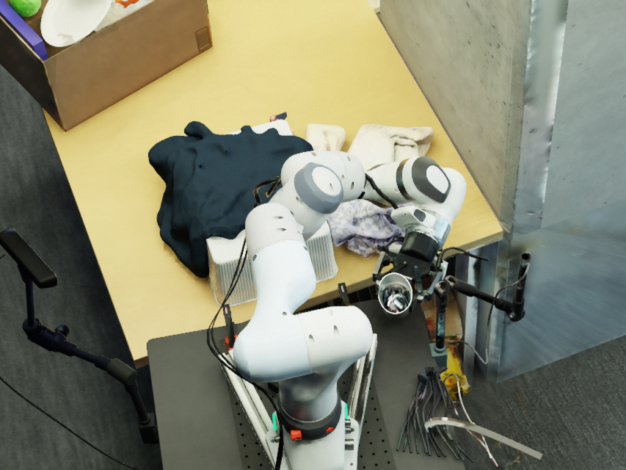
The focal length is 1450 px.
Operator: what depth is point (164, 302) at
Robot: Roughly 3.34m
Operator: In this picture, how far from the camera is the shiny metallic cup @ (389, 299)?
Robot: Roughly 3.10m
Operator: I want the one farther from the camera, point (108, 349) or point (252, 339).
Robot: Point (108, 349)
